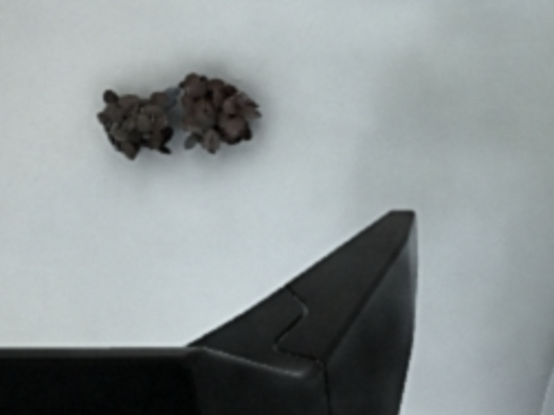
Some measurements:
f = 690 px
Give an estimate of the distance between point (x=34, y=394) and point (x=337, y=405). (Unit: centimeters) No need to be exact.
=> roughly 3 cm
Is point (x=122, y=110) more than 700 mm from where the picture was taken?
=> no
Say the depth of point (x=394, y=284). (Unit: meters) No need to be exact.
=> Depth: 0.09 m.
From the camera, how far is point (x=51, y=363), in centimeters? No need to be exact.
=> The depth is 4 cm.
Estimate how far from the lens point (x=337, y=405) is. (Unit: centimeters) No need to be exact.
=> I'd say 7 cm.
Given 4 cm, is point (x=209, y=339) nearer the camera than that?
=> no
